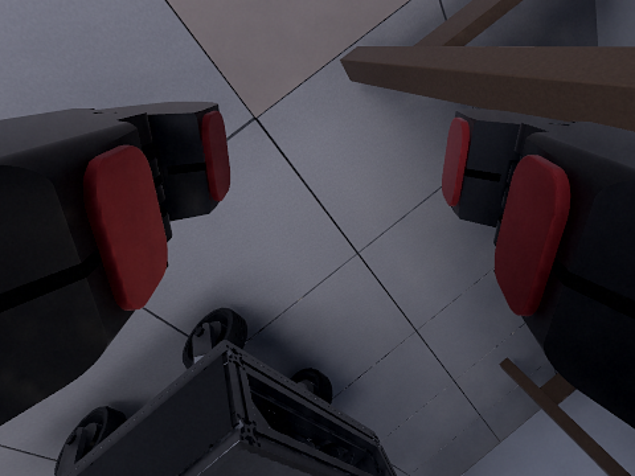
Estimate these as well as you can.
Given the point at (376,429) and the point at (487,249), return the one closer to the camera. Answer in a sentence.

The point at (487,249) is nearer the lens.

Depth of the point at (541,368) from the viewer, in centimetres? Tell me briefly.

Looks like 151.2 cm.

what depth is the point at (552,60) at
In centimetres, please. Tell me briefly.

27.4 cm.

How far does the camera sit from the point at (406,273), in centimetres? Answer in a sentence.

It's roughly 94.9 cm from the lens.

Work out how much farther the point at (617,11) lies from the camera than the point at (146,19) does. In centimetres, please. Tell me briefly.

About 18.9 cm further away.

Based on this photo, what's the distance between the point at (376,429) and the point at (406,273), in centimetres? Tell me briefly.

About 68.1 cm apart.

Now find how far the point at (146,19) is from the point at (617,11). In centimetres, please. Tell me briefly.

Best guess: 96.6 cm.

